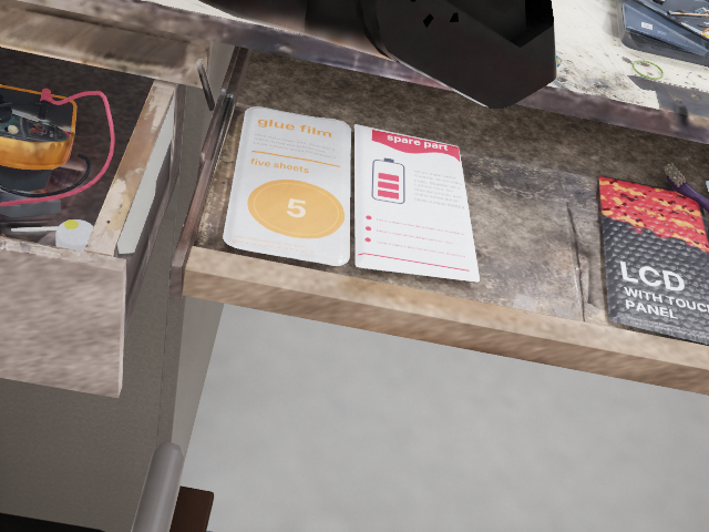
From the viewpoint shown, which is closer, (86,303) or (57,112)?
(86,303)

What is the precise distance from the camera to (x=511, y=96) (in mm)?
443

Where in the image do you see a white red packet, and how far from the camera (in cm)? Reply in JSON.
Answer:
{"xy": [410, 172], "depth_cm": 76.5}

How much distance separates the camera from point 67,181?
2.854ft

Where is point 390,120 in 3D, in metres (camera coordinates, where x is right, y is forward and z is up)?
(0.031, 0.829, 0.126)

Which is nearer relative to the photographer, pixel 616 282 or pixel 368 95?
pixel 616 282

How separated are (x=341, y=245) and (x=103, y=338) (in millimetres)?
181

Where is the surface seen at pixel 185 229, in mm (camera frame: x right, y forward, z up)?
(-119, 673, 25)

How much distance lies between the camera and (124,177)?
0.692 m

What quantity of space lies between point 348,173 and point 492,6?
0.343m

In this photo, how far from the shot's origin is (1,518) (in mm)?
1014

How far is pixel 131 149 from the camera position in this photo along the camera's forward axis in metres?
0.716

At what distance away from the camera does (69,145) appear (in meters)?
0.825

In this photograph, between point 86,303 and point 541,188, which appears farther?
point 541,188

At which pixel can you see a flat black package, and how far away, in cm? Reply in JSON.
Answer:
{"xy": [651, 258], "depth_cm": 75.3}

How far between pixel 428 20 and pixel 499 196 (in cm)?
40.6

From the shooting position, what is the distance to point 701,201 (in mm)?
812

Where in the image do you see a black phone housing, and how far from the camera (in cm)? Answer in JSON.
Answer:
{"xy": [661, 50], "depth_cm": 81.5}

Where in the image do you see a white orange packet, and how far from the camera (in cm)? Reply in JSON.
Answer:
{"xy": [279, 195], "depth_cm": 71.3}

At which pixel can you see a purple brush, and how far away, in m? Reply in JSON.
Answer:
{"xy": [675, 181], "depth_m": 0.820}

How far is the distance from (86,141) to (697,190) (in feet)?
1.852

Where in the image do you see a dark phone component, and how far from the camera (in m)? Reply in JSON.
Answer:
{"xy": [655, 29], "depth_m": 0.826}

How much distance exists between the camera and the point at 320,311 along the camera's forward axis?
0.664 meters
